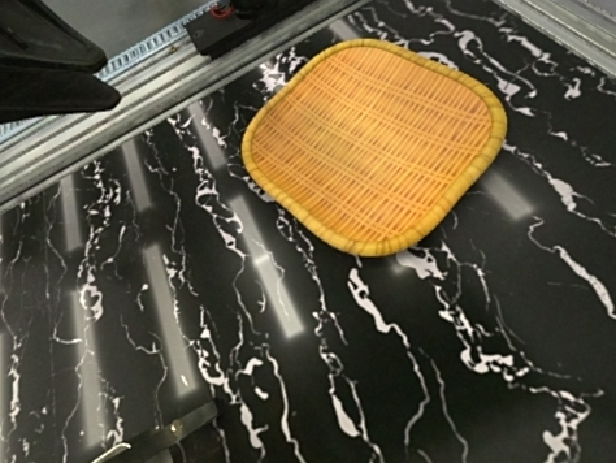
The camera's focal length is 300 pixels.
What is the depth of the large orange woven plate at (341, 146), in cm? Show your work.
Physical span ~ 20.0 cm
Opposite edges: (300, 222), (439, 63)
Apparent span = sqrt((439 - 300)**2 + (222 - 63)**2) = 211 px
Distance from the camera = focal length * physical span / apparent span = 300 * 20.0 / 211 = 28.4 cm
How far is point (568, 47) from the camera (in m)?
0.312
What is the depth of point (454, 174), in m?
0.241
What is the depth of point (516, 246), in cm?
23.0
